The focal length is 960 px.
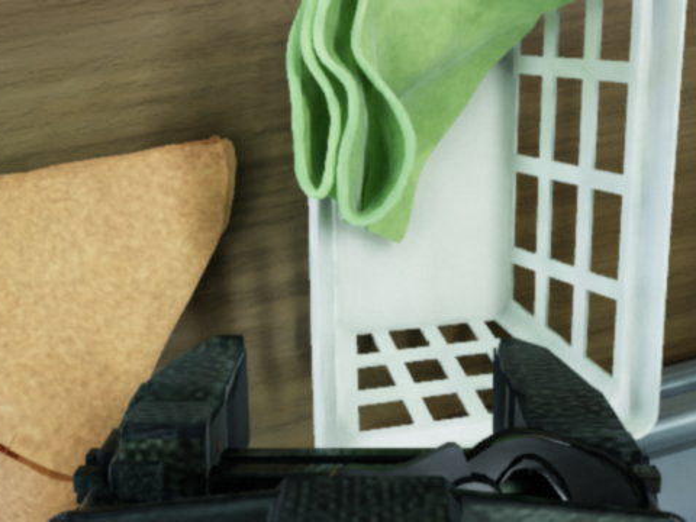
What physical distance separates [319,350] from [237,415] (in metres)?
0.061

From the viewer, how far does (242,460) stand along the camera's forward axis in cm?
16.9

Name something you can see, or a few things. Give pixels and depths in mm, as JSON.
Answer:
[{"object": "white basket", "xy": [463, 242], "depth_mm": 313}]

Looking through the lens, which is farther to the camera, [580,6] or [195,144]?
[580,6]

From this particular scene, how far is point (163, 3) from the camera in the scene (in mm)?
276

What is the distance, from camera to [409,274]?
311 millimetres

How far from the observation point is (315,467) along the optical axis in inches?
6.48

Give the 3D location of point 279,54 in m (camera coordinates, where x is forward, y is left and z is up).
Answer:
(0.287, 0.021, 0.062)

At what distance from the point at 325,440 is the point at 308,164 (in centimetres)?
8.1

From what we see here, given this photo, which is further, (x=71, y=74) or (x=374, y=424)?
(x=374, y=424)

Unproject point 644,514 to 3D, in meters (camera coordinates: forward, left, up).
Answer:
(0.145, -0.045, -0.038)

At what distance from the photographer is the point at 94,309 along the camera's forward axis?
261 millimetres

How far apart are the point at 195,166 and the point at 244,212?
0.029 m

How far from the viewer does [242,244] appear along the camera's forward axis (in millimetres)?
298

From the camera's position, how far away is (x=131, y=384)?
26.5 cm

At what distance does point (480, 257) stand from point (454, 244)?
0.035ft

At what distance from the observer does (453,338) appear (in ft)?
1.058

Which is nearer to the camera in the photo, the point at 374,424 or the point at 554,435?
the point at 554,435
